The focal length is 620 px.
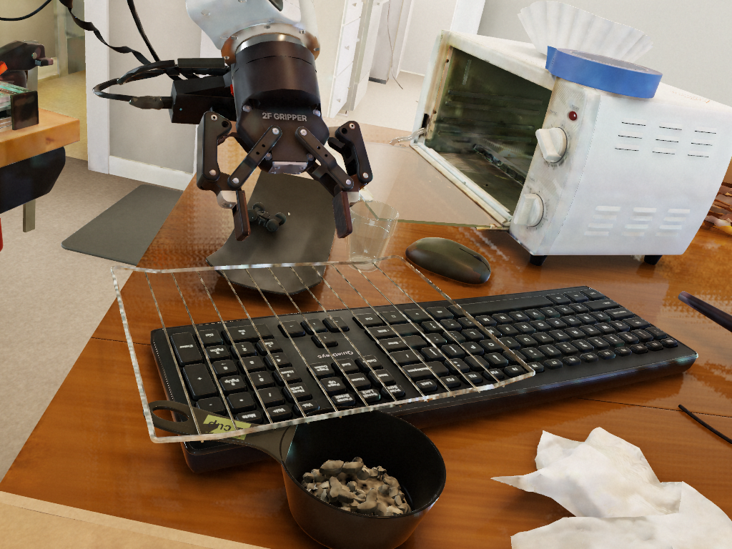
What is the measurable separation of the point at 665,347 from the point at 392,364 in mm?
267

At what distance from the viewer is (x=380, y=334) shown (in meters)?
0.486

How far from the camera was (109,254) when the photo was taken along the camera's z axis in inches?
80.64

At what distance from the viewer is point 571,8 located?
2.358 ft

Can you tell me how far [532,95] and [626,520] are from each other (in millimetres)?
763

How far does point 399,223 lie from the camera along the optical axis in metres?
0.750

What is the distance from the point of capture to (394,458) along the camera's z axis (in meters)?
0.377

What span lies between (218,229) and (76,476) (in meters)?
0.343

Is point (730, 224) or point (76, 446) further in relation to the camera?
point (730, 224)

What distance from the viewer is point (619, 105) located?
626 mm

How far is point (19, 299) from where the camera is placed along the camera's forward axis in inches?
69.26

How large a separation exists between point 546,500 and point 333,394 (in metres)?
0.152

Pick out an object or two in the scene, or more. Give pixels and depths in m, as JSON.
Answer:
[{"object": "tiny buggy", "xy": [259, 206], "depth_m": 0.657}, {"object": "dark computer mouse", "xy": [457, 256], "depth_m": 0.635}, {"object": "blue tape roll", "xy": [624, 78], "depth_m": 0.610}]

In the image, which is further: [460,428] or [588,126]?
[588,126]

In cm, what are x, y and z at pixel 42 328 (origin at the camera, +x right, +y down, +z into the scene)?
(-87.5, 14.6, 166.5)

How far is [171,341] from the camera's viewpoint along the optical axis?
1.442 ft

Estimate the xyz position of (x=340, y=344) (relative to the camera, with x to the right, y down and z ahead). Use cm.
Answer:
(-1.9, 5.4, 47.1)
